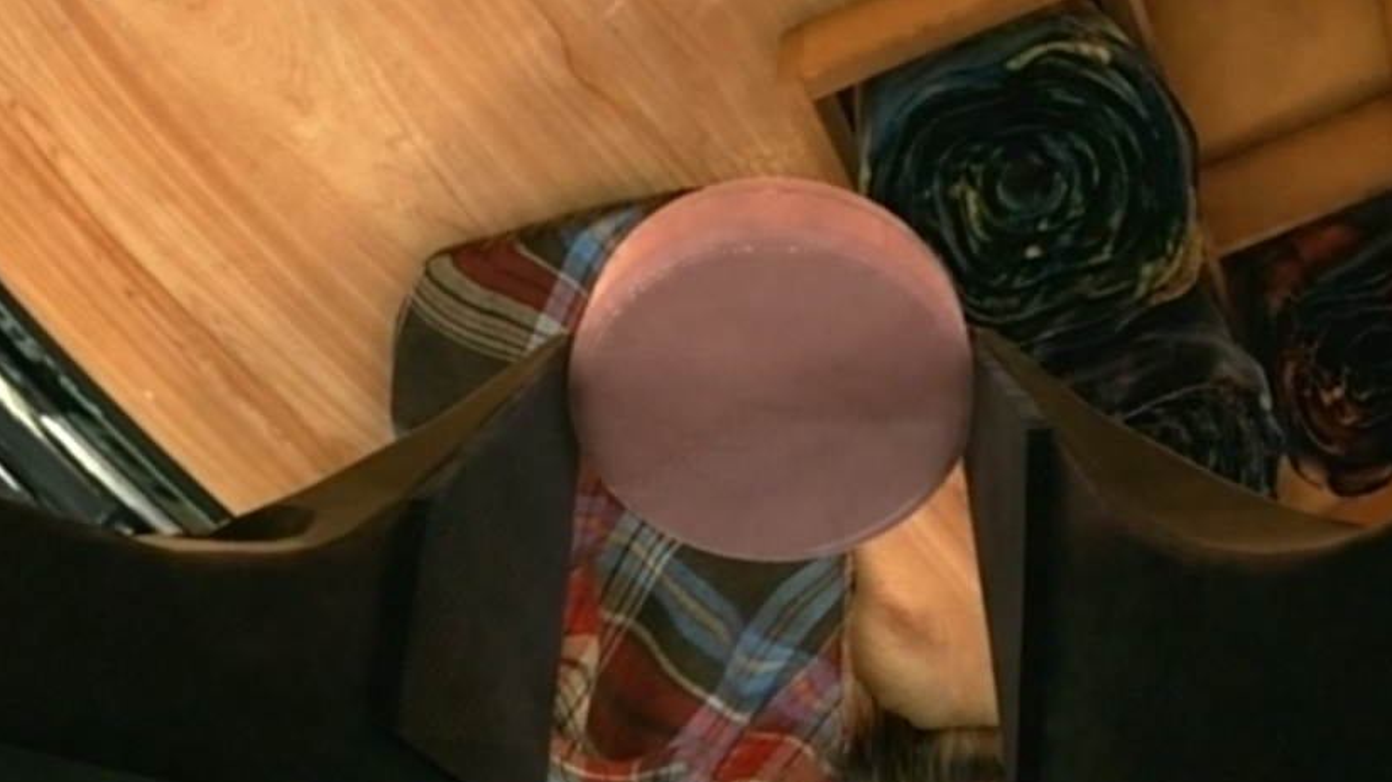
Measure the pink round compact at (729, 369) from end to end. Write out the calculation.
Physical size ≈ 5.3 cm
Endpoints: (569, 369), (972, 369)
Size in the image = 972 - 569 = 403 px
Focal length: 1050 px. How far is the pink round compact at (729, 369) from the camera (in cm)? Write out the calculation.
Distance from the camera = focal length · physical size / size in the image = 1050 · 5.3 / 403 = 13.8 cm
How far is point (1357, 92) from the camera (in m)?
0.28
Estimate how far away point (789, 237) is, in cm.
12.6
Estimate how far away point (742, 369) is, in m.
0.13
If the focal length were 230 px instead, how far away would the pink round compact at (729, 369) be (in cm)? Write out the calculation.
Distance from the camera = focal length · physical size / size in the image = 230 · 5.3 / 403 = 3.0 cm
